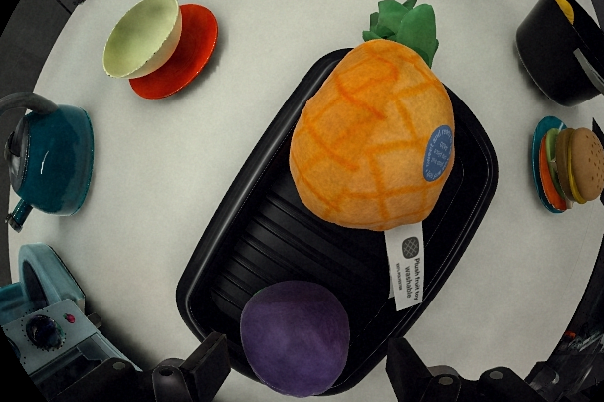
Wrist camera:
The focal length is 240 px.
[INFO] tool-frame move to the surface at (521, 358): right 25.9 cm / down 12.3 cm / forward 7.4 cm
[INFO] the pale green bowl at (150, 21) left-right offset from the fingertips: left 14.9 cm
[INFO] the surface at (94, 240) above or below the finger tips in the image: above
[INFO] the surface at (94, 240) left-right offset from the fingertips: left 22.6 cm
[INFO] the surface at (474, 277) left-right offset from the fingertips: right 13.9 cm
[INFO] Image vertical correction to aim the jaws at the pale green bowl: up
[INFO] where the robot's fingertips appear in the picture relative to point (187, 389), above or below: above
